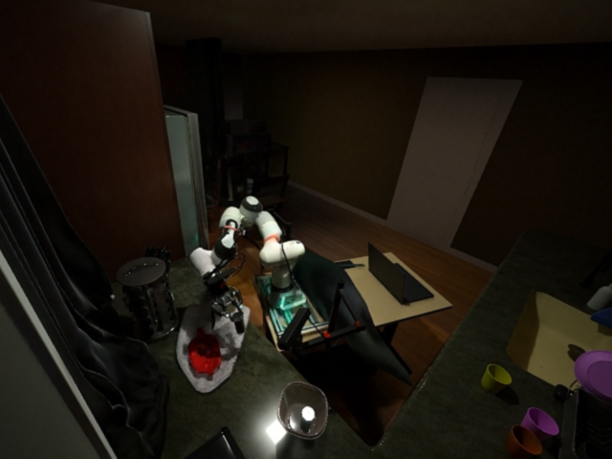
(1) Determine whether the orange cup near 527,447 is located at a distance greater than 84 inches from the camera. Write 1 for yes and 0 for no.
Solution: 0
(2) Estimate how far from the lens the grey towel near 198,316 is.
Solution: Estimated at 49.5 inches.
(3) farther from camera: the surface at 133,302 than the laptop near 405,283? Write 1 for yes and 0 for no.
Solution: 0
(4) please estimate depth for the clear container near 300,391
Solution: Somewhere near 38.6 inches.
